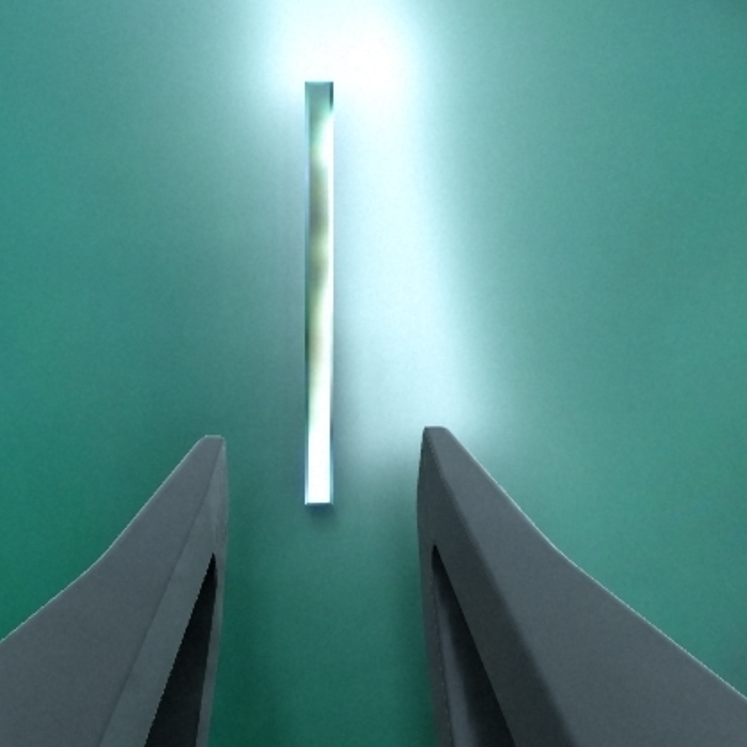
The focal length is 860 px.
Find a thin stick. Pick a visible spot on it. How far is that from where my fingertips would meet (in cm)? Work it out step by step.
Where the fingertips would meet: pixel (322, 469), depth ≈ 11.4 cm
Thin stick: pixel (316, 93), depth ≈ 15.6 cm
Forward = object depth - fingertip depth = 15.6 - 11.4 = 4.2 cm
Right of the fingertips ≈ -0.1 cm
Down from the fingertips ≈ -5.9 cm
Straight-line distance = √(forward² + right² + down²) = √(4.2² + (-0.1)² + (-5.9)²) = 7.2 cm
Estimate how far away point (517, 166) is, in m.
0.162
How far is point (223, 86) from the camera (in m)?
0.161
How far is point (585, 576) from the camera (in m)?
0.073
